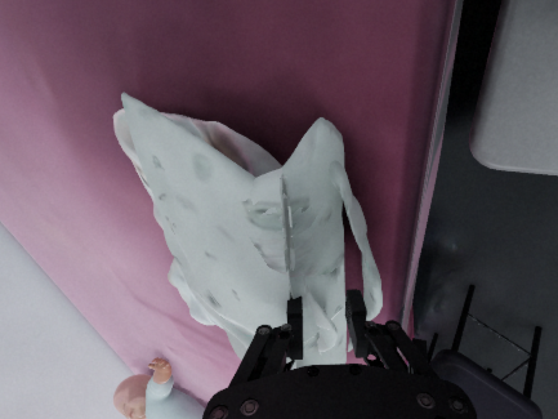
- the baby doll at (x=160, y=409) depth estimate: 25.9 inches
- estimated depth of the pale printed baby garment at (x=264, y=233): 4.9 inches
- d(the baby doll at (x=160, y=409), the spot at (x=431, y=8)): 33.2 inches
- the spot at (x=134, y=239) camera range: 13.9 inches
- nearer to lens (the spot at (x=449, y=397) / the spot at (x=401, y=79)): The spot at (x=449, y=397)
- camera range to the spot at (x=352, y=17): 4.8 inches
